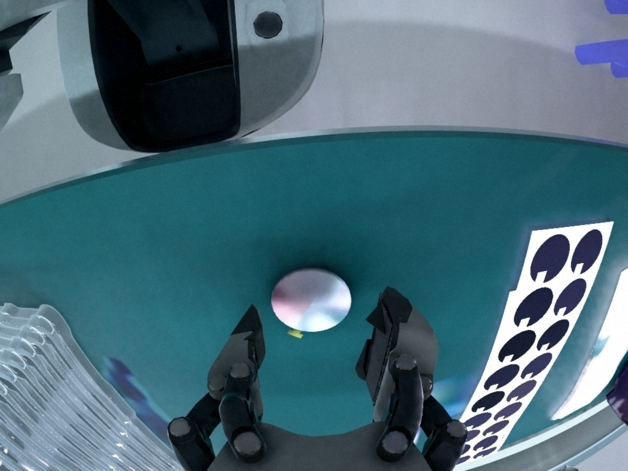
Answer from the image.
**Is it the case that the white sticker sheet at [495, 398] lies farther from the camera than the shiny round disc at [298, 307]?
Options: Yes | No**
Yes

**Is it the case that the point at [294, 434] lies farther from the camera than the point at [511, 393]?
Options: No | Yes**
No

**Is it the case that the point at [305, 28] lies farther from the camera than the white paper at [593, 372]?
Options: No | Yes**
Yes

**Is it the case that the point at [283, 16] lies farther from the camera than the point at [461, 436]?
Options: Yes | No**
Yes

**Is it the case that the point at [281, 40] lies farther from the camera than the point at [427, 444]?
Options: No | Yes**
Yes

